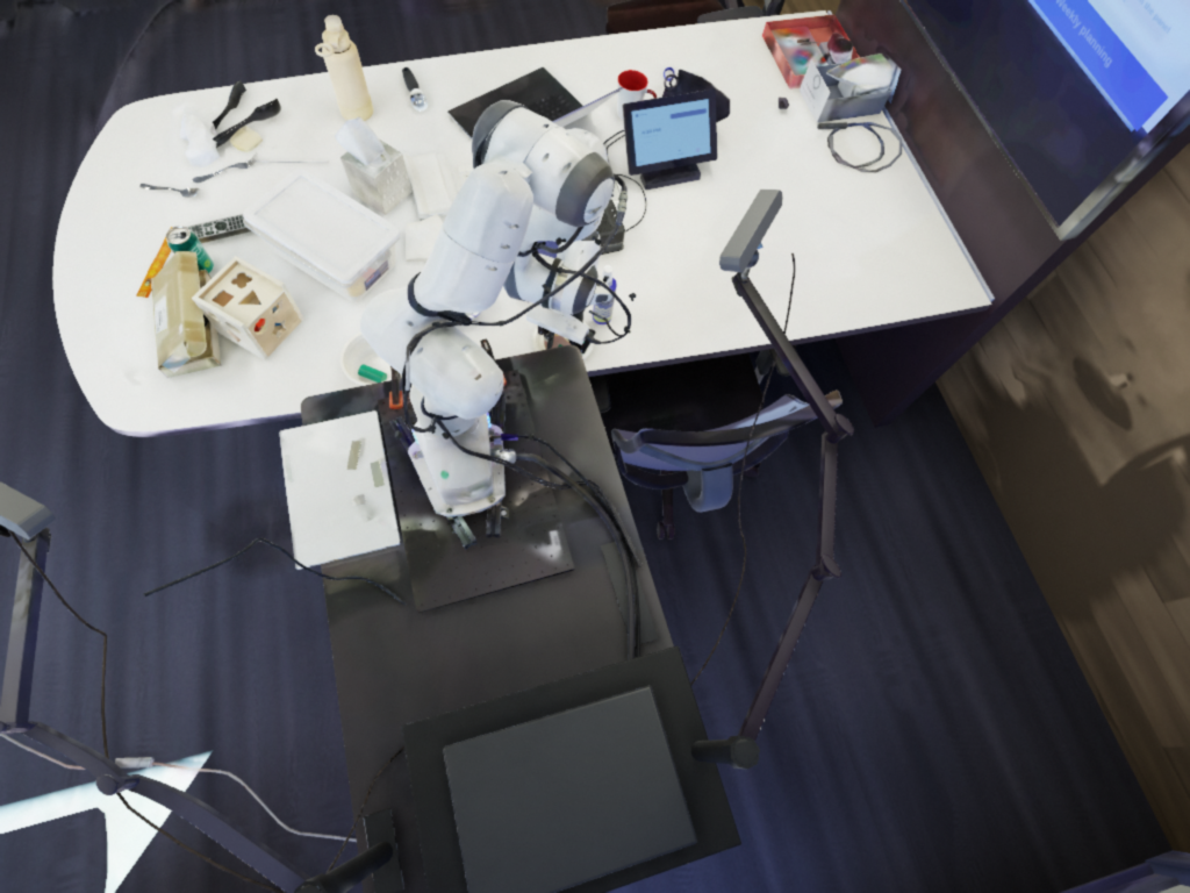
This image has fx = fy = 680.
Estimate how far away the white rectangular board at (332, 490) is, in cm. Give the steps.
True span ≈ 19.4 cm
Opposite edges: (287, 498), (389, 480)
Apparent span = √((389 − 287)² + (498 − 480)²) = 104 px
Depth = focal length × true span ÷ apparent span = 680 × 19.4 ÷ 104 = 126.8 cm
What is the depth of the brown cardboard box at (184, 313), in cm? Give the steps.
True span ≈ 28.5 cm
Opposite edges: (178, 251), (190, 373)
Apparent span = √((190 − 178)² + (373 − 251)²) = 123 px
Depth = focal length × true span ÷ apparent span = 680 × 28.5 ÷ 123 = 157.6 cm
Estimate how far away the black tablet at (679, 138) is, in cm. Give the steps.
True span ≈ 26.2 cm
Opposite edges: (626, 147), (716, 133)
Apparent span = √((716 − 626)² + (147 − 133)²) = 91 px
Depth = focal length × true span ÷ apparent span = 680 × 26.2 ÷ 91 = 195.8 cm
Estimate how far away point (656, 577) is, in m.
2.226
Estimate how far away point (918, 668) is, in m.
2.163
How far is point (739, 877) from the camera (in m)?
1.897
